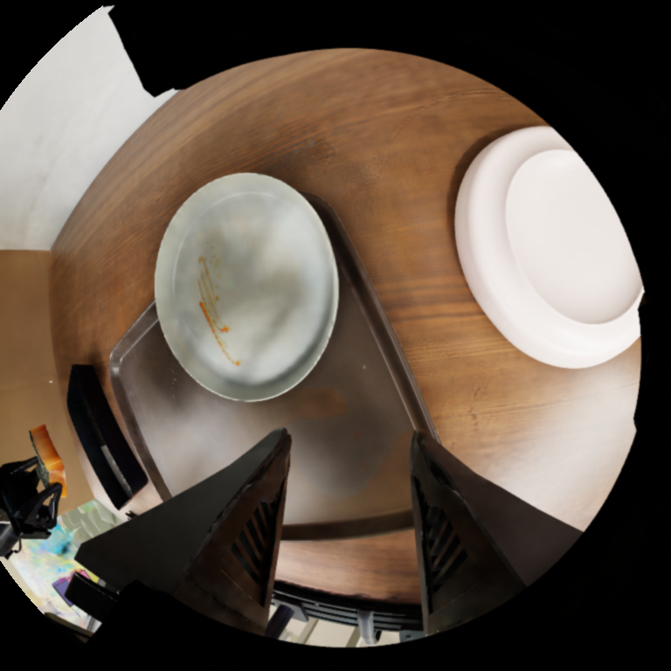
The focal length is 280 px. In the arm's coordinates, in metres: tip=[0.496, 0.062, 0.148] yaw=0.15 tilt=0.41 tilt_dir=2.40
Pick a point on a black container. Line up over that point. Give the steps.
Black container: pixel (125, 470)
Going straight down, the gripper lands at: (394, 377)
Gap right in the picture ≈ -0.391 m
Gap up in the picture ≈ -0.200 m
Picture right, in the arm's axes = (cos(yaw), sin(yaw)) = (cos(0.15), sin(0.15)) = (0.989, 0.149)
Picture up, in the arm's axes = (-sin(yaw), cos(yaw)) = (-0.149, 0.989)
Move = gap right · picture right + gap up · picture up = -0.391 · (0.989, 0.149) + (-0.200) · (-0.149, 0.989) = (-0.357, -0.256) m
Target = tip + move = (0.496, 0.062) + (-0.357, -0.256) = (0.139, -0.194) m
Length of the move = √((-0.357)² + (-0.256)²) = 0.439 m
Lined up before the move (within 0.02 m)? 0.439 ≥ 0.02, so no
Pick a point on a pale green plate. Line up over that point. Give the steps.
Pale green plate: pixel (243, 293)
Going straight down, the gripper lands at: (394, 377)
Gap right in the picture ≈ -0.122 m
Gap up in the picture ≈ 0.061 m
Picture right, in the arm's axes = (cos(yaw), sin(yaw)) = (cos(0.15), sin(0.15)) = (0.989, 0.149)
Picture up, in the arm's axes = (-sin(yaw), cos(yaw)) = (-0.149, 0.989)
Move = gap right · picture right + gap up · picture up = -0.122 · (0.989, 0.149) + 0.061 · (-0.149, 0.989) = (-0.130, 0.042) m
Target = tip + move = (0.496, 0.062) + (-0.130, 0.042) = (0.366, 0.104) m
Length of the move = √((-0.130)² + 0.042²) = 0.137 m
Lined up before the move (within 0.02 m)? 0.137 ≥ 0.02, so no
